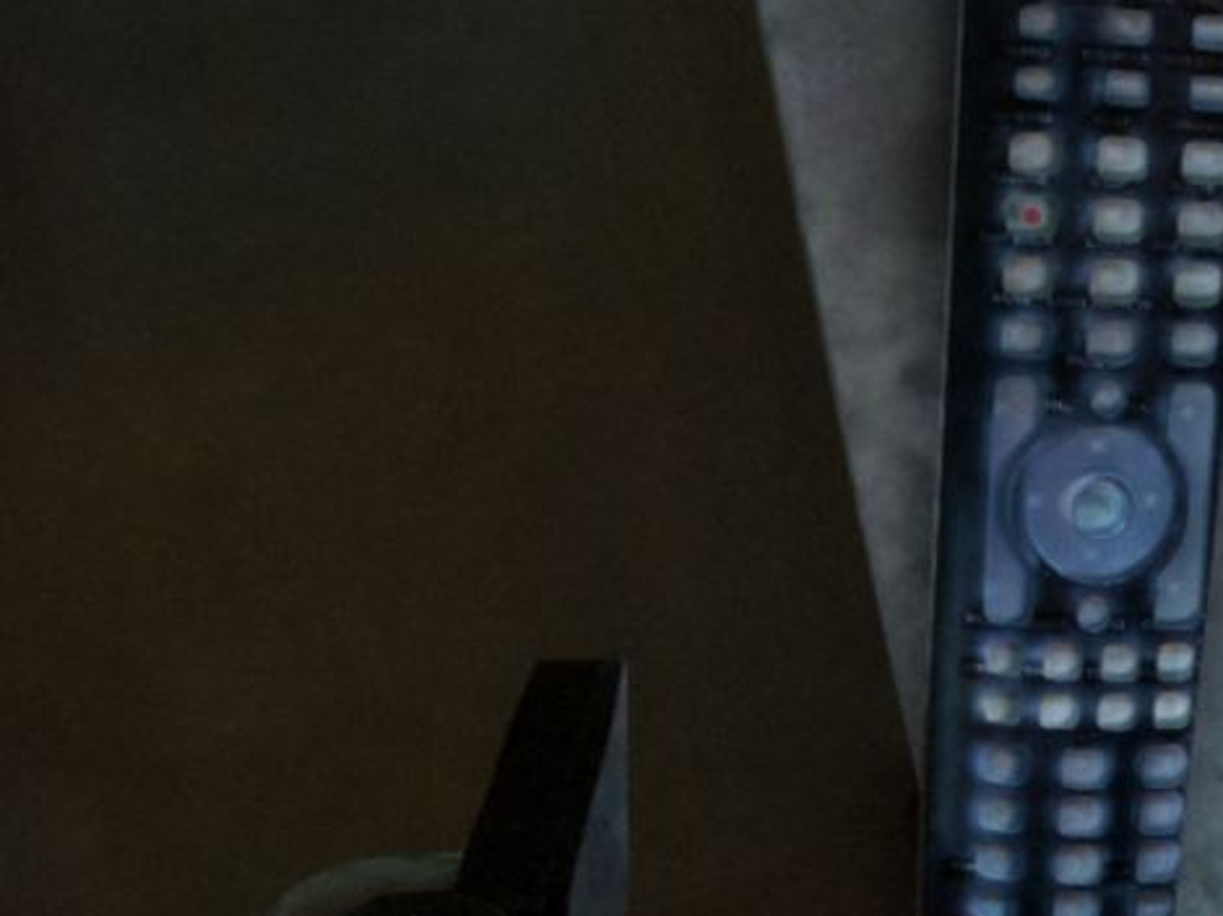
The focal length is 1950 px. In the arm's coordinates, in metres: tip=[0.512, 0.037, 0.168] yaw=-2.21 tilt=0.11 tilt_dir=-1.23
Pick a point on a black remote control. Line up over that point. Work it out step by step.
Black remote control: at (1122, 435)
Where the gripper would land: (914, 354)
Error right in the picture ≈ 0.032 m
Error up in the picture ≈ -0.009 m
Picture right, in the arm's axes = (cos(yaw), sin(yaw)) = (cos(-2.21), sin(-2.21)) = (-0.597, -0.803)
Picture up, in the arm's axes = (-sin(yaw), cos(yaw)) = (0.803, -0.597)
Move = error right × picture right + error up × picture up = 0.032 × (-0.597, -0.803) + (-0.009) × (0.803, -0.597) = (-0.026, -0.020) m
Goal = tip + move = (0.512, 0.037) + (-0.026, -0.020) = (0.486, 0.017) m
Distance to move = √((-0.026)² + (-0.020)²) = 0.033 m
Lined up to begin with (within 0.02 m)? 0.033 ≥ 0.02, so no
